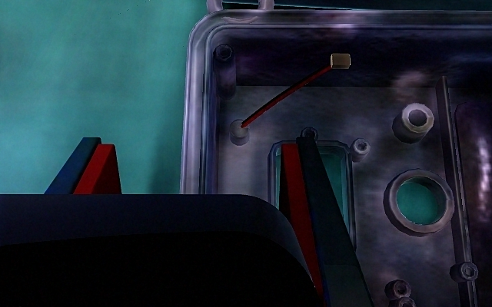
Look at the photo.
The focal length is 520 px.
Distance-wise, which is closer to the fingertips: the spot at pixel 480,7 or the spot at pixel 420,82? Reply in plain English.
That's the spot at pixel 420,82.
Looking at the image, how far left or right of the fingertips is the spot at pixel 393,140, in inches? Reply in plain English.
2.1 inches right, roughly.
If we only count the gripper's forward direction, how far is the spot at pixel 393,140 from the fingertips, in inches? Reply in plain English.
1.9 inches more.
